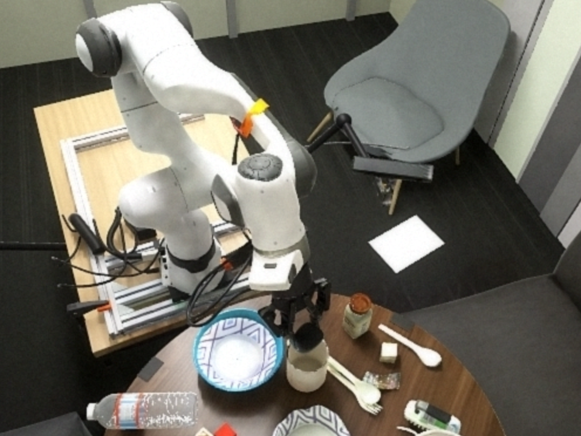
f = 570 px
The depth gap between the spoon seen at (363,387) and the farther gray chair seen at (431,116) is 1627 mm.
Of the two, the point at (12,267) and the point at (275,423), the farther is the point at (12,267).
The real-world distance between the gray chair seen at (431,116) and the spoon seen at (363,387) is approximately 1903 mm.
